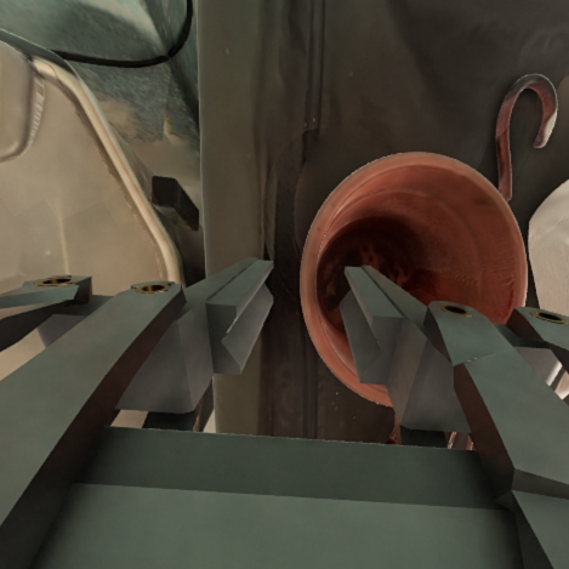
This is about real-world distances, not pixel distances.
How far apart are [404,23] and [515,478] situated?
0.259 meters

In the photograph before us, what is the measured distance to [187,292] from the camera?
0.062 m

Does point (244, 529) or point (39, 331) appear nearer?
point (244, 529)

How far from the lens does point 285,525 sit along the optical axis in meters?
0.014

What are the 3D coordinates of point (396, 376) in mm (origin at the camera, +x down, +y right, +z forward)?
(24, 30, 51)

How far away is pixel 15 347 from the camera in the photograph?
0.213m

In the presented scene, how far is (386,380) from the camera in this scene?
0.057 meters

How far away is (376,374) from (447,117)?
0.721 feet

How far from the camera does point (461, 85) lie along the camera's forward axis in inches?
6.91

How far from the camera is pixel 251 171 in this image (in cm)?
16.1

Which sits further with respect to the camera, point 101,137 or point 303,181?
point 101,137

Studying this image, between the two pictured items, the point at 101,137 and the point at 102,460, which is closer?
the point at 102,460

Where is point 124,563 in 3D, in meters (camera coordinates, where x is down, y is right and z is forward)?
(0.018, -0.010, 0.013)

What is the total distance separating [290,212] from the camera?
160 mm

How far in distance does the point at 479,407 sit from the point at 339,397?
169mm

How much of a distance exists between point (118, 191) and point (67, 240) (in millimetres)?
58

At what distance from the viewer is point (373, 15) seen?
17.0cm
